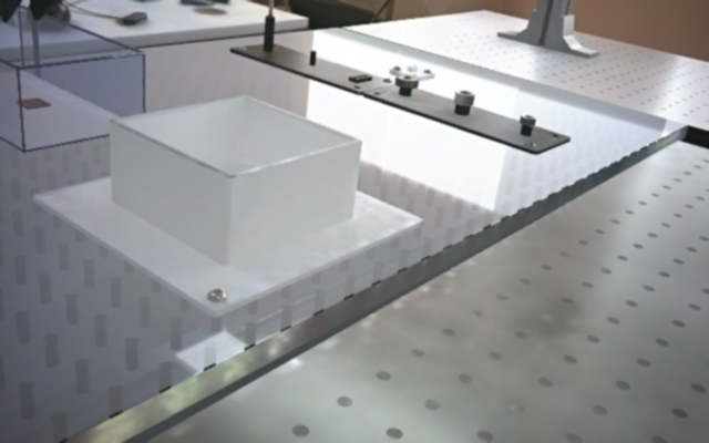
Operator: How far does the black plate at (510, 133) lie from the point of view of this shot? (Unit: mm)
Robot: 686 mm.
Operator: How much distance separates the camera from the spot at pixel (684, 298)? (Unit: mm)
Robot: 409 mm.
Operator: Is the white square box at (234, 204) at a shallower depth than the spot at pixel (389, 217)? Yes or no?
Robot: Yes.
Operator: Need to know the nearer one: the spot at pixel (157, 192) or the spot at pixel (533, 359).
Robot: The spot at pixel (533, 359).
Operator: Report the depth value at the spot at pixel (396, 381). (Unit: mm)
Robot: 313 mm.
